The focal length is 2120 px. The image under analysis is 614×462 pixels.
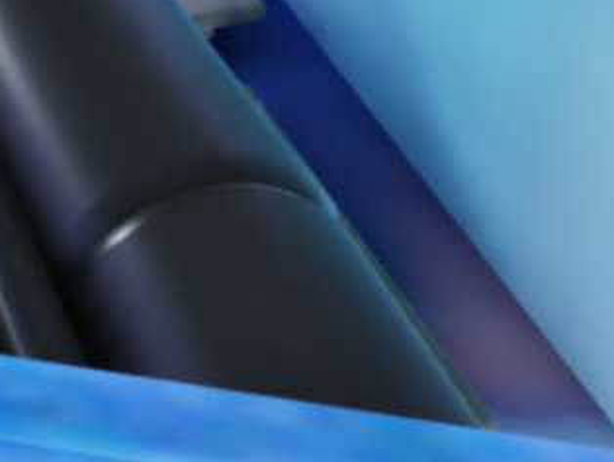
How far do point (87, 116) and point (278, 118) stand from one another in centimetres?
8.3

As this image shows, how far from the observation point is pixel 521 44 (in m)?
0.26

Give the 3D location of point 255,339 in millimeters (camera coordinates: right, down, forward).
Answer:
(-5, 10, 197)

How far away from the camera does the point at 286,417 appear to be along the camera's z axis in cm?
13.1

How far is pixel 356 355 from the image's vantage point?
0.20 m

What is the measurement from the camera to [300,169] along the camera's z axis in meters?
0.22

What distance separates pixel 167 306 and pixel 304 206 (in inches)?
0.82

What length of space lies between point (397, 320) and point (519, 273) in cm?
6.6

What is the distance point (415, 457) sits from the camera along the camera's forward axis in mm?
129

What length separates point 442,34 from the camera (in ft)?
0.92

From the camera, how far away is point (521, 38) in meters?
0.26

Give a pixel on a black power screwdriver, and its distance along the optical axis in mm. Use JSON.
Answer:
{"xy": [143, 163], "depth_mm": 216}

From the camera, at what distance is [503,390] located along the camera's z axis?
25.5cm

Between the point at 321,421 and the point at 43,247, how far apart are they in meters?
0.09

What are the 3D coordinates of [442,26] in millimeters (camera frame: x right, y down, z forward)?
(18, -27, 281)
